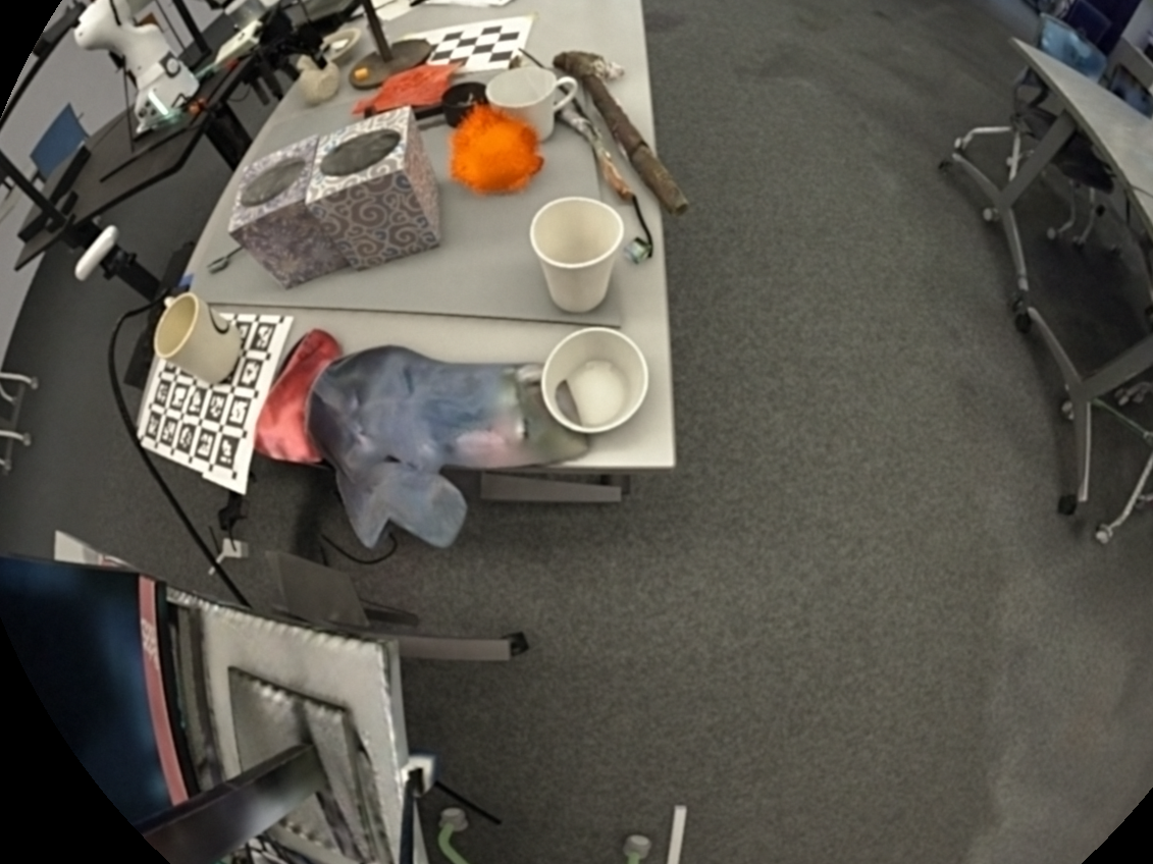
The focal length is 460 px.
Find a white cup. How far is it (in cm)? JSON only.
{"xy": [569, 254], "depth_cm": 45.3}
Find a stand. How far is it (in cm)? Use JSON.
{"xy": [395, 60], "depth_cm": 65.8}
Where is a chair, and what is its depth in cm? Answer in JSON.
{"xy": [630, 849], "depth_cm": 69.1}
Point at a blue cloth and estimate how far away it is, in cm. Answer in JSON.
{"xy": [379, 393], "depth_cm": 39.2}
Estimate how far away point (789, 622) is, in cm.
98.4
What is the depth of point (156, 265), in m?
1.44
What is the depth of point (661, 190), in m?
0.50
